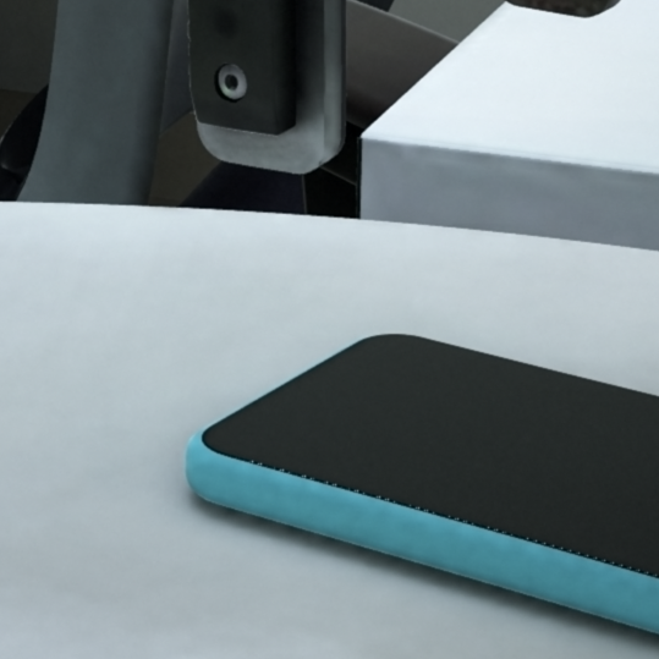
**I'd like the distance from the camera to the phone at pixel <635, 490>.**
447 mm

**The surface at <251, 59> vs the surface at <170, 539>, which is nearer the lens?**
the surface at <251, 59>

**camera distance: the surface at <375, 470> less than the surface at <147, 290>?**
yes

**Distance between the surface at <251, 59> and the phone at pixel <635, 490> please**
120 mm

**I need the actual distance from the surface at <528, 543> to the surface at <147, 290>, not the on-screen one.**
154 mm

